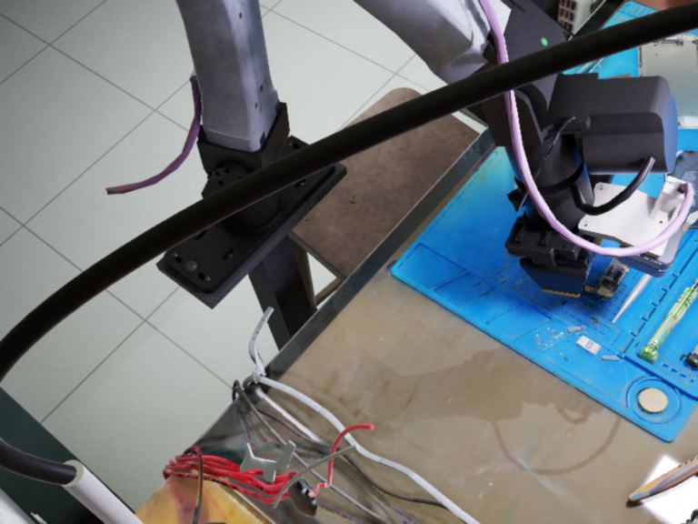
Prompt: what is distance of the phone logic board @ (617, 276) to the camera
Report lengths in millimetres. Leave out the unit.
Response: 843

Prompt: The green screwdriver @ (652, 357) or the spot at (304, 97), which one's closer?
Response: green screwdriver @ (652, 357)

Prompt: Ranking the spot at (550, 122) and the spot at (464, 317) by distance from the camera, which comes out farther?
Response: spot at (464, 317)

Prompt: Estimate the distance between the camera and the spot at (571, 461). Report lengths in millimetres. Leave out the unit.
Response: 759

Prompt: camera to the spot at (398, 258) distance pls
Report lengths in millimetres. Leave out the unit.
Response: 893

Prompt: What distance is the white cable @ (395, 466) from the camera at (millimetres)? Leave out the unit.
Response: 740

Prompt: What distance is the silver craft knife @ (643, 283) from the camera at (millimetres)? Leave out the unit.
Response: 831

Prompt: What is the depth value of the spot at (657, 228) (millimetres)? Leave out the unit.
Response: 719

